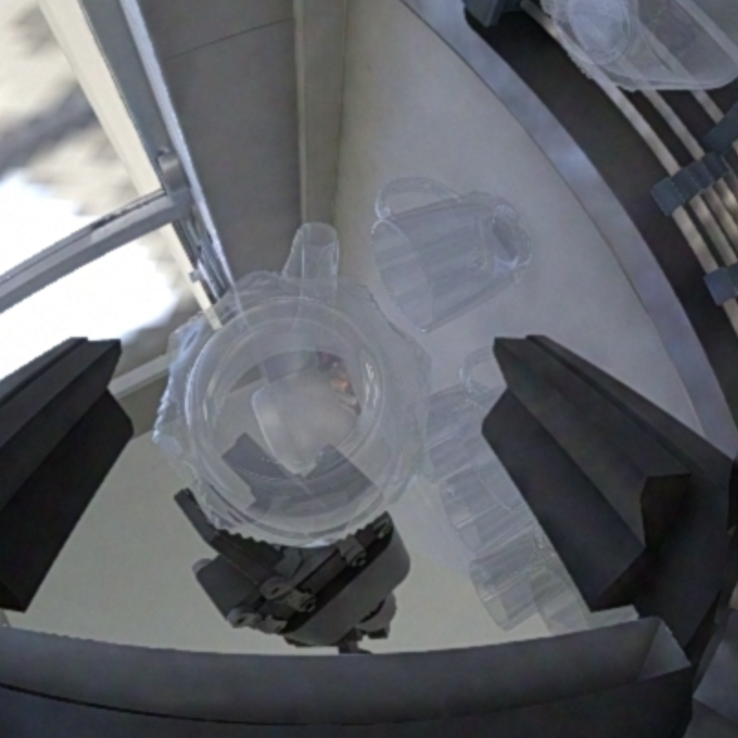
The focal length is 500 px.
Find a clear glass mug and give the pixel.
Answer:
[328, 442]

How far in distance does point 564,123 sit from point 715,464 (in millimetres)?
231

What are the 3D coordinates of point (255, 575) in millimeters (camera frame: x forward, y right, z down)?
(179, -43, 81)

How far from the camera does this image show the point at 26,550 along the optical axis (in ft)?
0.17

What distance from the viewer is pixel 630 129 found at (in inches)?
9.07

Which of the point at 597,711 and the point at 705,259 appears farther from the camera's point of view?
the point at 705,259

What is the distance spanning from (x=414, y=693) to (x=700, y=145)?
307mm

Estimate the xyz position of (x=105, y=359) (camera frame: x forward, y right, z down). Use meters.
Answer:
(0.082, -0.048, -0.002)

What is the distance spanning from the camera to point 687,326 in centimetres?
20.9

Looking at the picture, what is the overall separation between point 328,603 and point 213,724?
24.4 cm

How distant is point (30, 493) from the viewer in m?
0.06

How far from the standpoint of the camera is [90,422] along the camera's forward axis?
8.2 centimetres

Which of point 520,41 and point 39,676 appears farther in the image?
point 520,41

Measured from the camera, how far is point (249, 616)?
188 mm

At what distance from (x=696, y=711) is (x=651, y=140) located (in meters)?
0.26

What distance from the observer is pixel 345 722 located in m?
0.02

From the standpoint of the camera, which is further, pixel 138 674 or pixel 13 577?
pixel 13 577

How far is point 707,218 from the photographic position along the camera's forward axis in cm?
19.8
